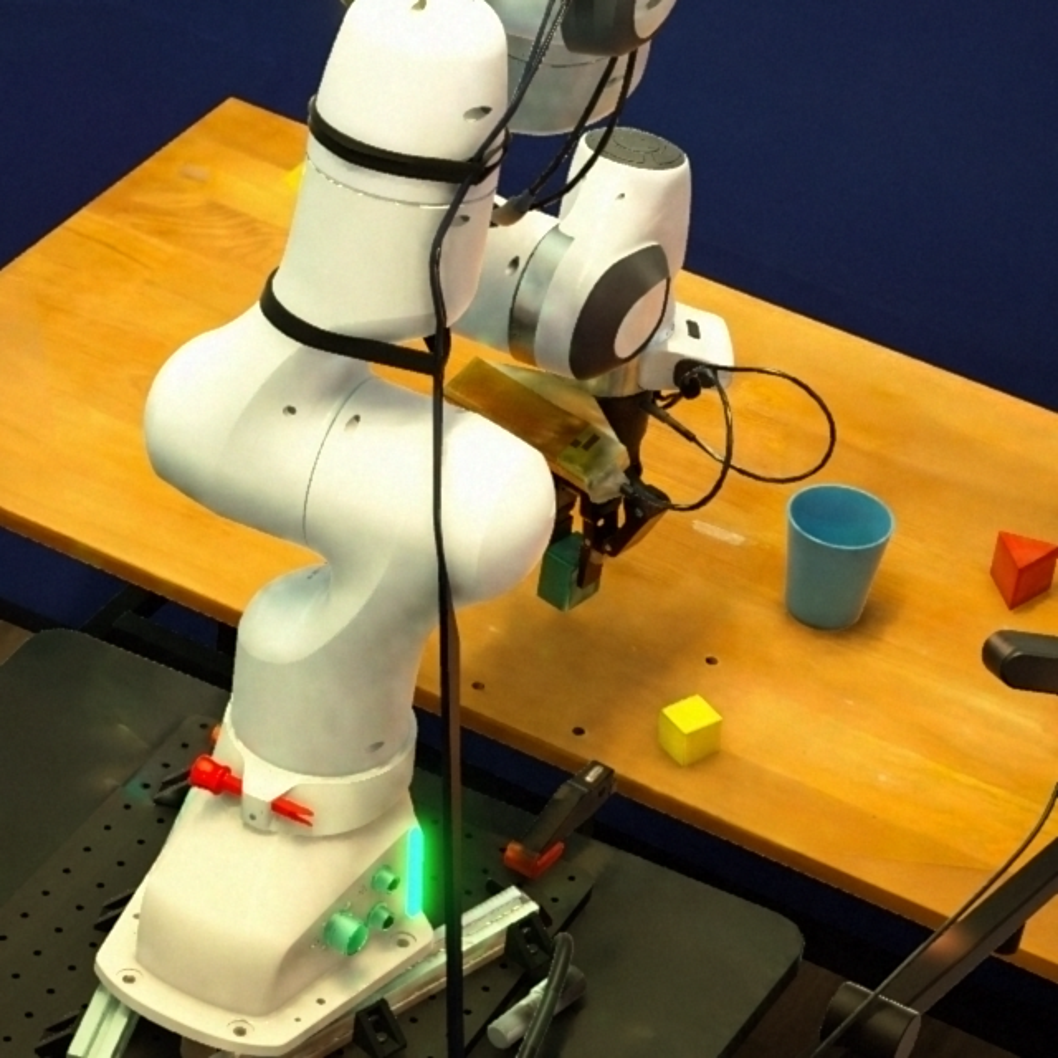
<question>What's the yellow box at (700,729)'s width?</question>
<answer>0.05 meters</answer>
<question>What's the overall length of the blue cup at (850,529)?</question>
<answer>0.11 meters</answer>
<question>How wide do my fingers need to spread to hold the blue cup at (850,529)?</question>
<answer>0.07 meters</answer>
